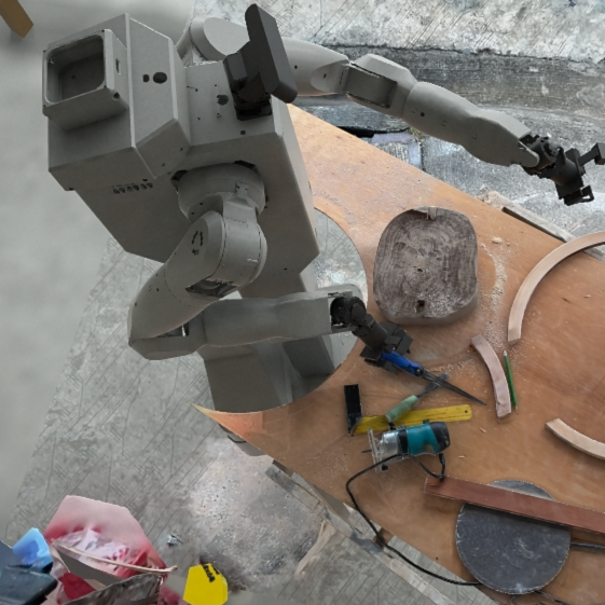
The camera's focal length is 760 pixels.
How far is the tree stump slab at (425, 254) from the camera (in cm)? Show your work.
Real span ~ 31.6 cm
Opposite edges: (425, 205), (425, 324)
Apparent span = 324 - 205 = 119 px
Distance from the camera = focal length * real span / apparent span = 760 * 31.6 / 119 = 201.8 cm
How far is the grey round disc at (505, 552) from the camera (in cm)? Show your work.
Real span ~ 24.3 cm
Opposite edges: (456, 540), (562, 566)
Apparent span = sqrt((562 - 456)**2 + (566 - 540)**2) = 109 px
Distance from the camera = focal length * real span / apparent span = 760 * 24.3 / 109 = 169.4 cm
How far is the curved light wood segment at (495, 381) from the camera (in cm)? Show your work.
Real span ~ 21.5 cm
Opposite edges: (479, 334), (507, 415)
Apparent span = sqrt((507 - 479)**2 + (415 - 334)**2) = 86 px
Distance from the camera = focal length * real span / apparent span = 760 * 21.5 / 86 = 190.0 cm
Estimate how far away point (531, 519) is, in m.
1.726
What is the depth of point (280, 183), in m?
1.398
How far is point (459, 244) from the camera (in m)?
1.898
